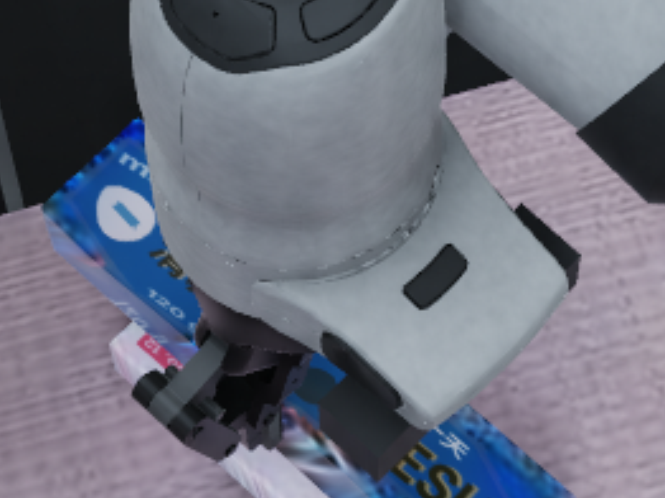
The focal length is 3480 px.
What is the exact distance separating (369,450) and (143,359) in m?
0.226

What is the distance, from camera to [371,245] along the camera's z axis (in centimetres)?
101.2

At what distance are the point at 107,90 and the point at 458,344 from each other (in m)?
0.933

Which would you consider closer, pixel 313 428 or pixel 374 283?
pixel 374 283

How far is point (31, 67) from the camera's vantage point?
194.4 centimetres

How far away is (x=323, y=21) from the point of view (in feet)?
2.958

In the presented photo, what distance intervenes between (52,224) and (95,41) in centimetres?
72.3

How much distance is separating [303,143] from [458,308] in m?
0.117

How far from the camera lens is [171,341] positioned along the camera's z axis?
1.234m

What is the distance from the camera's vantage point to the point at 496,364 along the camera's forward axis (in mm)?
1031

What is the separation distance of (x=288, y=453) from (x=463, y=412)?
0.227ft

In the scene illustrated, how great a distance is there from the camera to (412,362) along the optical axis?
3.356ft

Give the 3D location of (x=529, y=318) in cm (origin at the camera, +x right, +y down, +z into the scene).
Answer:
(5.9, 2.1, 103.3)

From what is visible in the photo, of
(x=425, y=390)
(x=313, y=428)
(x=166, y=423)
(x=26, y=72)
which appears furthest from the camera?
(x=26, y=72)

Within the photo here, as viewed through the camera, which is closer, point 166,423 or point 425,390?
point 425,390

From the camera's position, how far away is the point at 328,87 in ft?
2.987

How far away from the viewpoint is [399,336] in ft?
3.357

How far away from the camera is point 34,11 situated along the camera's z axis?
1.956 m

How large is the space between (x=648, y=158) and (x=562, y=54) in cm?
3.7

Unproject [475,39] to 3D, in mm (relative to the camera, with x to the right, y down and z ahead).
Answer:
(41, -59, 986)

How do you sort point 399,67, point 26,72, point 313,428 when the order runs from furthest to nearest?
point 26,72, point 313,428, point 399,67

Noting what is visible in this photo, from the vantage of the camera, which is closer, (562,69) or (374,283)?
(562,69)

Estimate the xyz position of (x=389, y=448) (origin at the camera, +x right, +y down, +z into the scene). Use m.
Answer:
(0.017, 0.060, 1.044)
